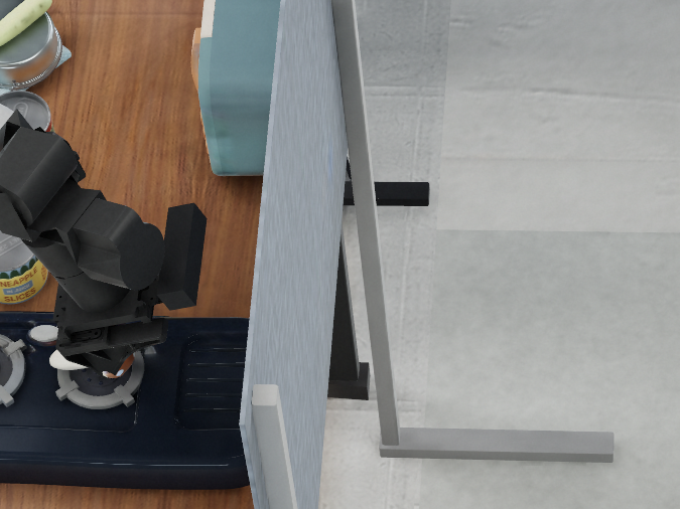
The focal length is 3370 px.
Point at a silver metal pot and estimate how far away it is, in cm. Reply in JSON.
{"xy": [39, 43], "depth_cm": 325.8}
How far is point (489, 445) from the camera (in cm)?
376.9
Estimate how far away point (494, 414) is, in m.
3.813
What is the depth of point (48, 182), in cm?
279.0
